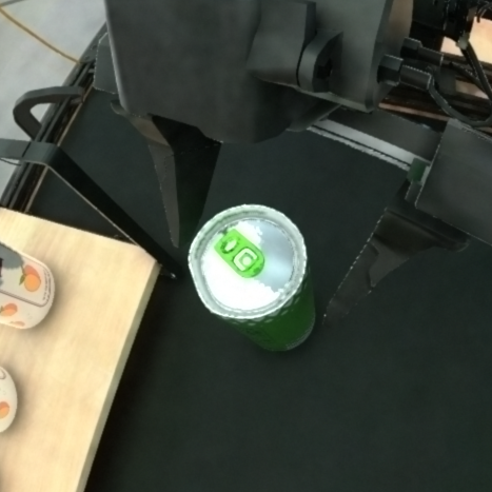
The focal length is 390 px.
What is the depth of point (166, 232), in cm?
33.7
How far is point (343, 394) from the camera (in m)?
0.26
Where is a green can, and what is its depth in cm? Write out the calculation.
Pixel: (254, 249)
Edge pixels: (196, 286), (310, 272)
Span in the image = sqrt((310 - 196)^2 + (286 - 272)^2) = 115 px
Physical span: about 5.0 cm
Depth = focal length * physical span / span in the image = 390 * 5.0 / 115 = 17.0 cm
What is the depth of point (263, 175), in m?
0.33
